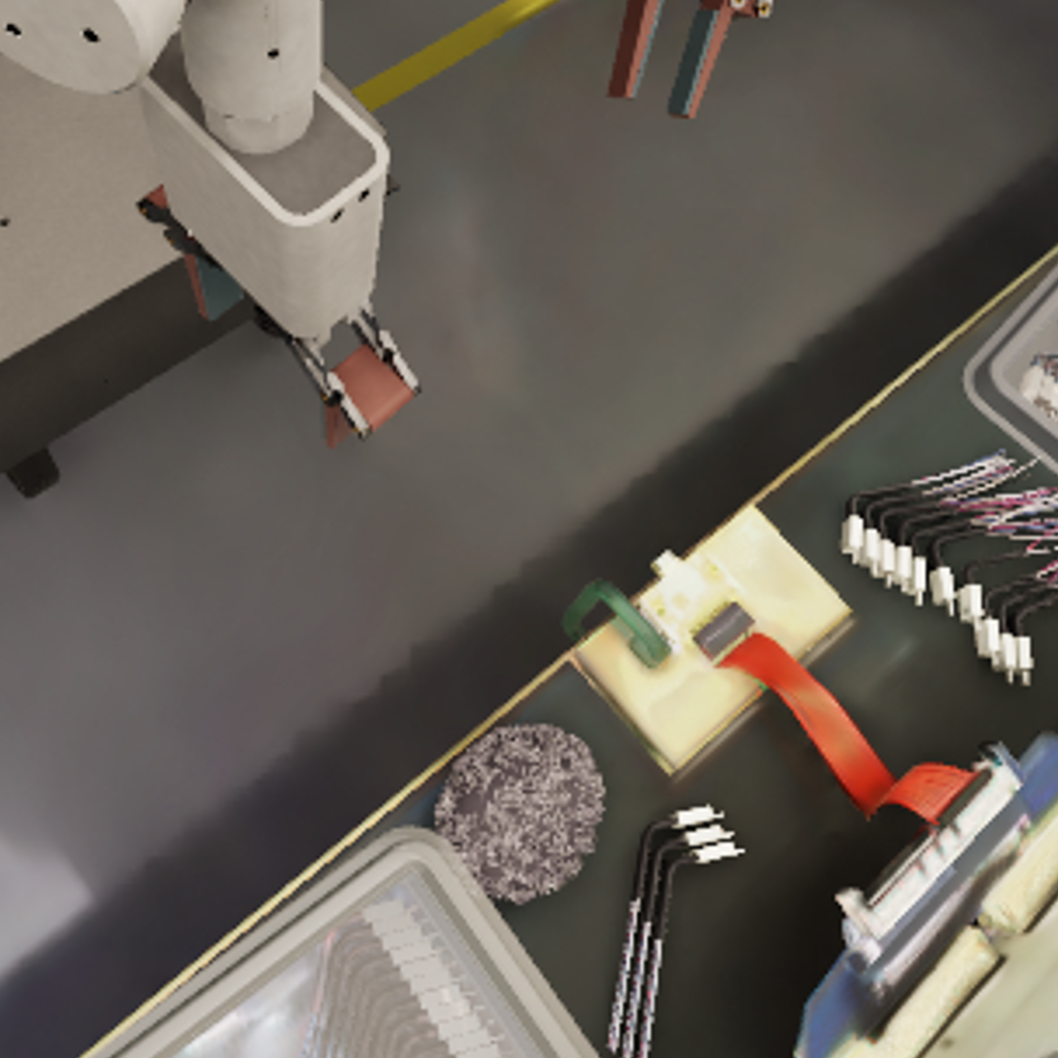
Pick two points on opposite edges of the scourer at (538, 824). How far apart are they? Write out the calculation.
Actual size ≈ 7.6 cm
Edge pixels: (477, 741), (575, 873)
Apparent size = √((575 - 477)² + (873 - 741)²) = 164 px
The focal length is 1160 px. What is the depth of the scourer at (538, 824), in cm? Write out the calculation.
Distance from the camera = focal length · actual size / apparent size = 1160 · 7.6 / 164 = 53.8 cm
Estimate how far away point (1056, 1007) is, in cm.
42.1
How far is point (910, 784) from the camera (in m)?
0.49
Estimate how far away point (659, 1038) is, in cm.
54.8
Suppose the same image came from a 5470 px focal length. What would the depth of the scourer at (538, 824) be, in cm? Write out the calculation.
Distance from the camera = focal length · actual size / apparent size = 5470 · 7.6 / 164 = 253.5 cm
